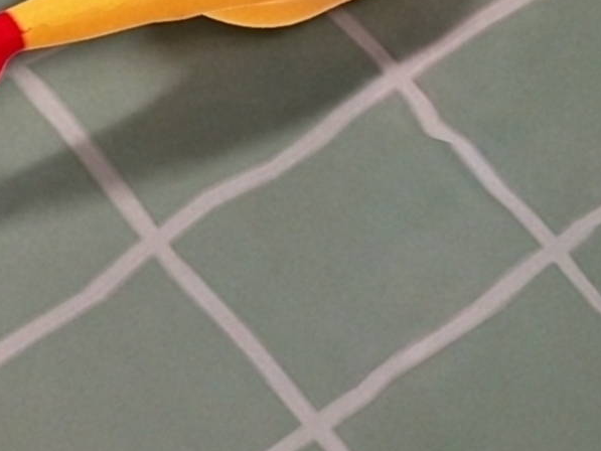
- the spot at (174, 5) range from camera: 56 cm
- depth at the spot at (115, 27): 56 cm
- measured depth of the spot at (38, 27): 56 cm
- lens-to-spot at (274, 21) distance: 58 cm
